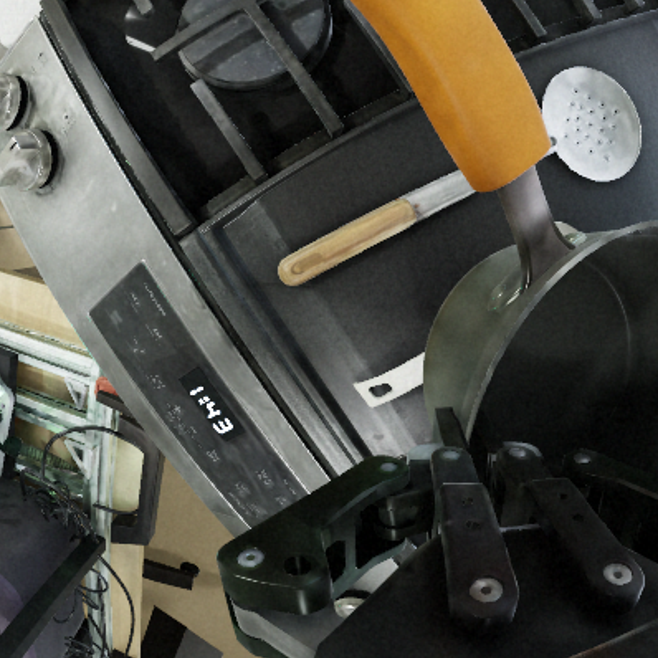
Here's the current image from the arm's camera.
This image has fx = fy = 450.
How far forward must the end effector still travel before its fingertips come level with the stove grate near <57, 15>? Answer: 4.7 in
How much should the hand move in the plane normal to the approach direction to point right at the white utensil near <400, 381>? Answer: left 0.4 in; down 1.0 in
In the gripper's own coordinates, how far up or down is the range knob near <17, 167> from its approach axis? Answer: up 5.9 in
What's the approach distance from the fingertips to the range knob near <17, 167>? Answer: 5.0 in
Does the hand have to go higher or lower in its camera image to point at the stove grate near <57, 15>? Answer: up
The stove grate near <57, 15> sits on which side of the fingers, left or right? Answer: left
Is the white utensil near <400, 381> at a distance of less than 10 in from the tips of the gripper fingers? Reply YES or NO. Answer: YES
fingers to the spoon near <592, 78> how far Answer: 11.7 in
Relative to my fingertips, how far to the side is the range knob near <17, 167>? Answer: left 11.9 in
